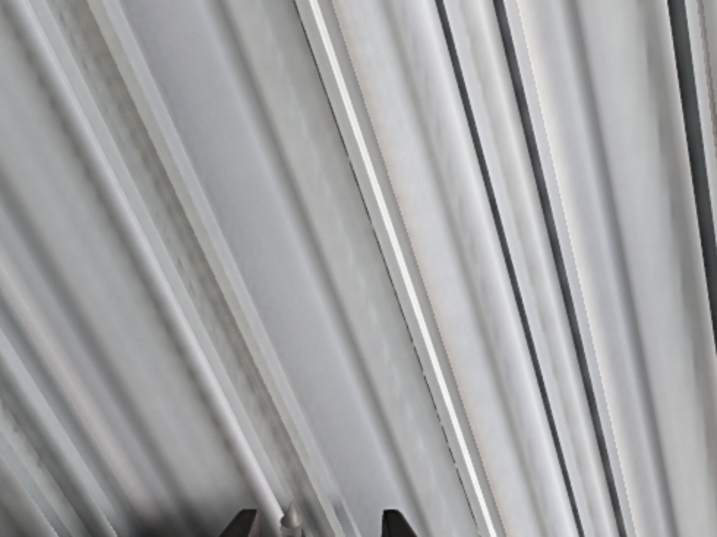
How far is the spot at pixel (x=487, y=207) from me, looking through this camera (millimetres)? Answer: Around 93 mm.
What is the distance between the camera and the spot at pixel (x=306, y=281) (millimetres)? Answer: It's roughly 93 mm from the lens.
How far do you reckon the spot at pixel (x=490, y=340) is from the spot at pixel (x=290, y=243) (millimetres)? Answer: I get 42 mm.
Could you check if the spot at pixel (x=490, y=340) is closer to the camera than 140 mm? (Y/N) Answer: Y.
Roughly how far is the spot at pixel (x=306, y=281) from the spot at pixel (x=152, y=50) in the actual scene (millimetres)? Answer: Around 43 mm, point to point.
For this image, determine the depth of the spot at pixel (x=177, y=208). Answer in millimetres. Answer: About 85 mm.
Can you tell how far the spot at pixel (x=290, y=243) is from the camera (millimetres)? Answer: It's 90 mm away.
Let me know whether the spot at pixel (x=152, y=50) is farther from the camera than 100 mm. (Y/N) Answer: N.
